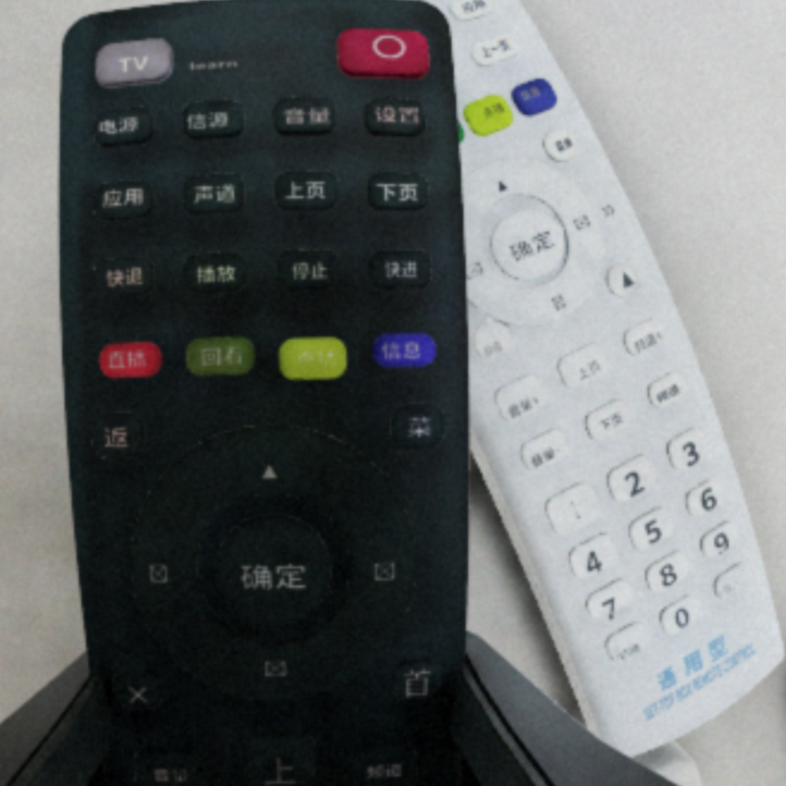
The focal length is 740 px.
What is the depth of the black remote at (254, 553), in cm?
8.5
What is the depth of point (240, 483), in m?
0.08
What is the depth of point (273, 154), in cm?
7.5
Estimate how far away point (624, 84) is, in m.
0.14
